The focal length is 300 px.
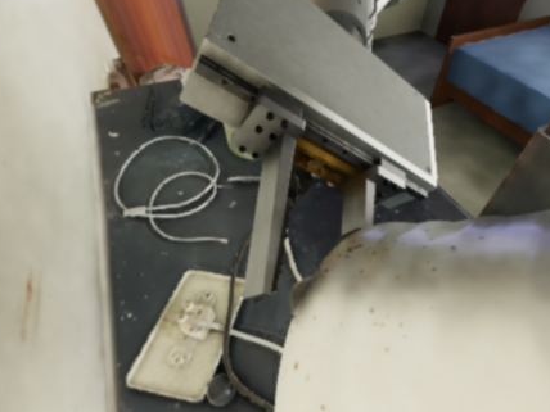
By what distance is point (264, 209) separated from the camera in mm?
147

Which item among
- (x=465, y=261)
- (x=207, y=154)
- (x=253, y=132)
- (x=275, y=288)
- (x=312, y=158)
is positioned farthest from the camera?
(x=207, y=154)

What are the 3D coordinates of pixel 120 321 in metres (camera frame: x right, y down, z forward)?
(-0.152, 0.117, 0.320)

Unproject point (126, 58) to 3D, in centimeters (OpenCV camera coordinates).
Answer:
(-65.3, -65.9, 149.1)

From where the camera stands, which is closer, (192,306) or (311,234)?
(192,306)

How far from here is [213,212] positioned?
41.5 centimetres

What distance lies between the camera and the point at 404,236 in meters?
0.123

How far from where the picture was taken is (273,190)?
0.145 m

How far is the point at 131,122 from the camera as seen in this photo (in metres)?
0.558

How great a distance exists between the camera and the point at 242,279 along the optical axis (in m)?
0.334

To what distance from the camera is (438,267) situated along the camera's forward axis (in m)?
0.093

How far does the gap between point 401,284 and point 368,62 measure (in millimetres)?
164

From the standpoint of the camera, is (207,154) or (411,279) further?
(207,154)

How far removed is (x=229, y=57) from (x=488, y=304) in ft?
0.454

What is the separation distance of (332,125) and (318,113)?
11 millimetres

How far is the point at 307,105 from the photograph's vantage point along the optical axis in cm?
15.8

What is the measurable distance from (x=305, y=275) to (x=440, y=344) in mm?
268
